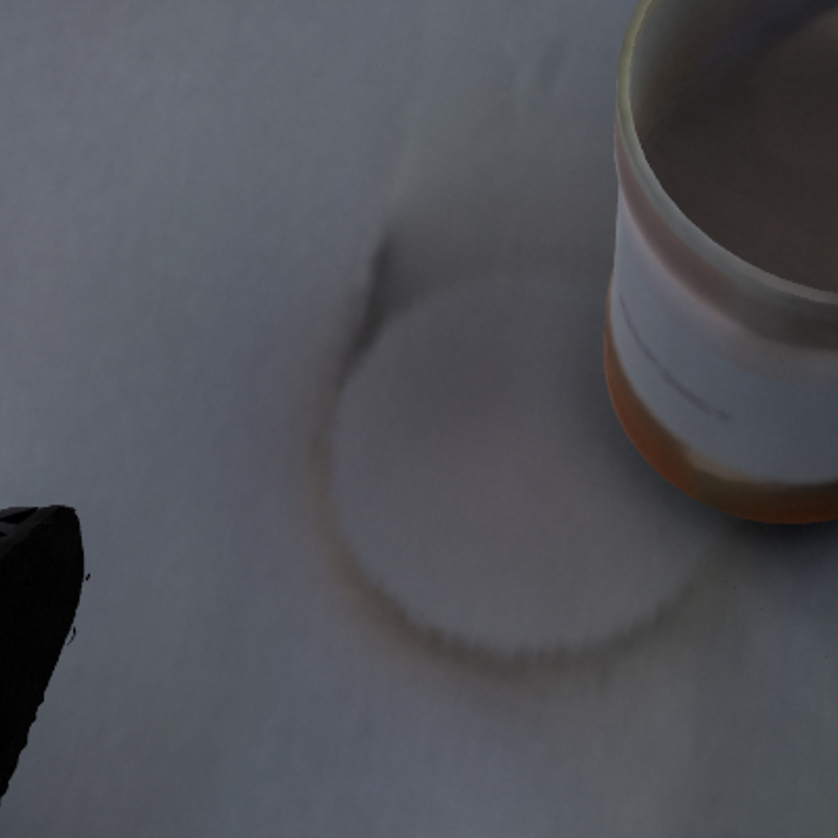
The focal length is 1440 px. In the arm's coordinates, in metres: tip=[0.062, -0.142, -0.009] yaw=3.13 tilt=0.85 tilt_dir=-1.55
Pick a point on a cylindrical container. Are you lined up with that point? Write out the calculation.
Cylindrical container: at (761, 172)
Where the gripper would land if lowered straight down: (509, 643)
Error right in the picture ≈ 0.040 m
Error up in the picture ≈ 0.061 m
Picture right, in the arm's axes = (cos(yaw), sin(yaw)) = (cos(3.13), sin(3.13)) = (-1.000, 0.012)
Picture up, in the arm's axes = (-sin(yaw), cos(yaw)) = (-0.012, -1.000)
Move = error right × picture right + error up × picture up = 0.040 × (-1.000, 0.012) + 0.061 × (-0.012, -1.000) = (-0.041, -0.061) m
New position = tip + move = (0.062, -0.142) + (-0.041, -0.061) = (0.021, -0.203) m
Distance to move = √((-0.041)² + (-0.061)²) = 0.073 m
Lined up (within 0.02 m)? 0.073 ≥ 0.02, so no
